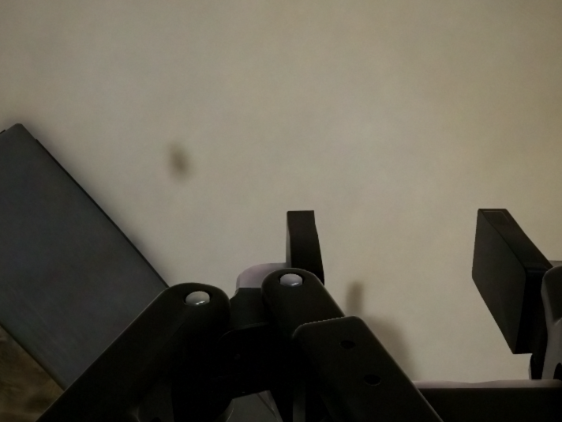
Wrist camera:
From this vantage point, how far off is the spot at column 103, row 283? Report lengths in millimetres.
about 297 mm

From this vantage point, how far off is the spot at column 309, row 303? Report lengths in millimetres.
about 117 mm

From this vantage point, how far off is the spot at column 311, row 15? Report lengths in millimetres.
about 314 mm

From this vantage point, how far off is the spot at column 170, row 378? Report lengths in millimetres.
about 104 mm

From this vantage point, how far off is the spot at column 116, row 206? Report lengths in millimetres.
about 347 mm

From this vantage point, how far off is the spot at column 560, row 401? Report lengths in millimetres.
about 95 mm

